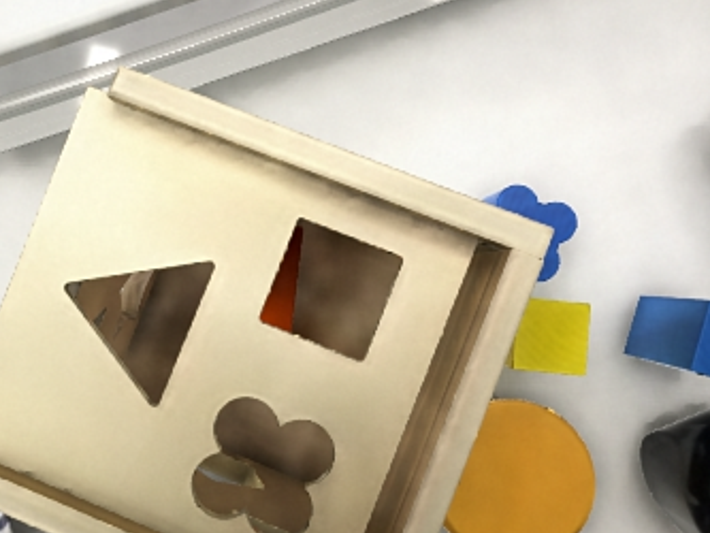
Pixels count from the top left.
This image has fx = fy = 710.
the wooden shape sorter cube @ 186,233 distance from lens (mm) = 219
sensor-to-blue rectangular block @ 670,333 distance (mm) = 324
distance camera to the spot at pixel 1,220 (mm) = 340
